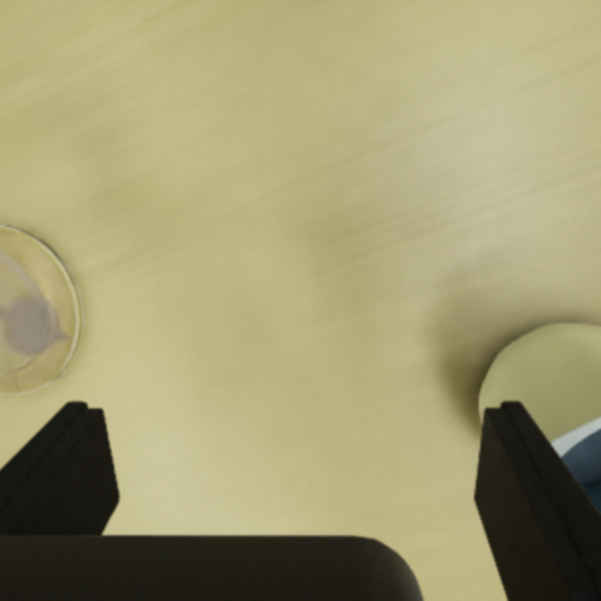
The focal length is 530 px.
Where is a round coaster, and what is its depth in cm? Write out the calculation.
Pixel: (10, 277)
Endpoints: (10, 225), (10, 394)
Size in the image = 394 − 225 = 169 px
Physical size ≈ 9.0 cm
Depth = focal length × physical size / size in the image = 530 × 9.0 / 169 = 28.2 cm
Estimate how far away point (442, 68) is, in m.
0.229
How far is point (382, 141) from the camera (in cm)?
23.8
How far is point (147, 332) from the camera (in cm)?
27.0
